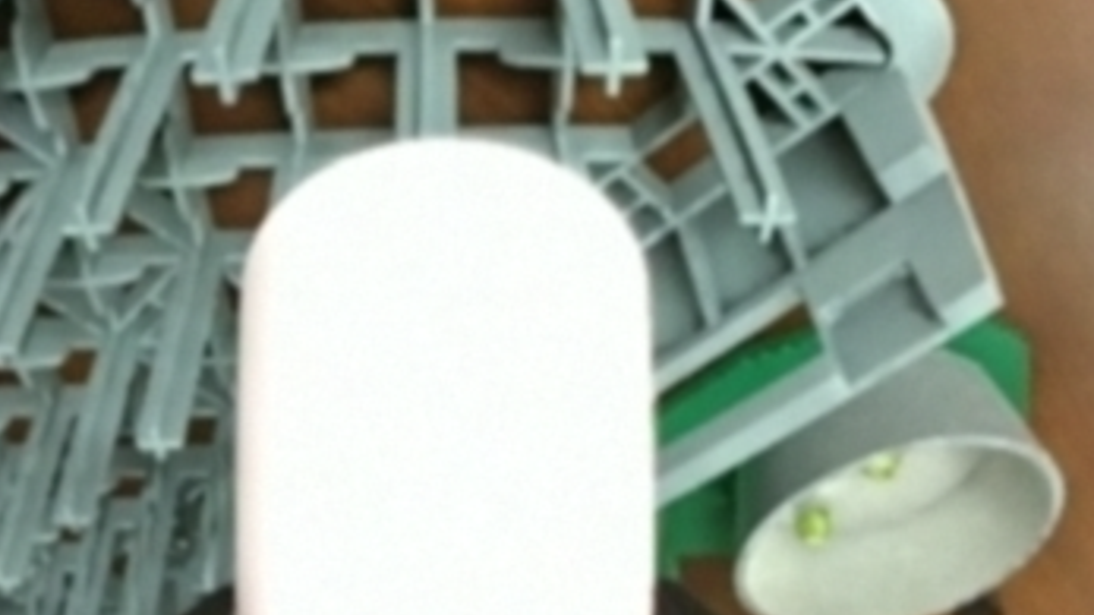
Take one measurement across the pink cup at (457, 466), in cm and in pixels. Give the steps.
Physical span ≈ 6.1 cm
Edges: (236, 466), (649, 466)
Span in pixels = 649 − 236 = 413 px
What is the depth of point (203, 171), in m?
0.294
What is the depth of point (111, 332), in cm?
34.9
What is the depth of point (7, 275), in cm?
25.8
